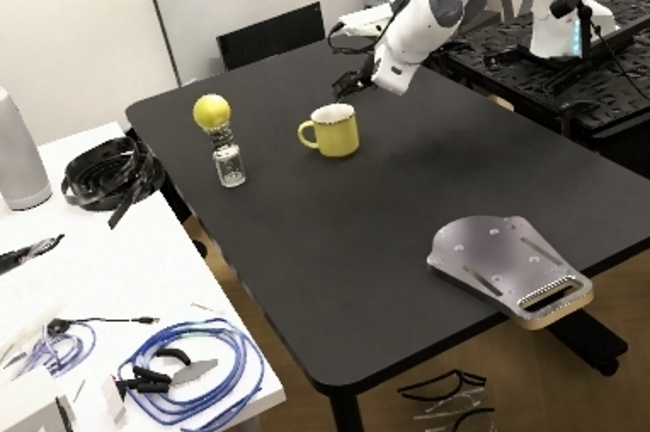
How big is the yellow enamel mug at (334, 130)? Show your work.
True span ≈ 12.4 cm
Edges: (298, 130), (356, 130)
Apparent span = 356 - 298 = 58 px
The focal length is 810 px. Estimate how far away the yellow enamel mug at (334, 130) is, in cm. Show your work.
Distance = focal length × true span / apparent span = 810 × 12.4 / 58 = 173.2 cm
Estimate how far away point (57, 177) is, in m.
1.884
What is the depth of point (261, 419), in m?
2.097
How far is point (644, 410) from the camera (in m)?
1.917
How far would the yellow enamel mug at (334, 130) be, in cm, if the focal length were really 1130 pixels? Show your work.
Distance = focal length × true span / apparent span = 1130 × 12.4 / 58 = 241.6 cm
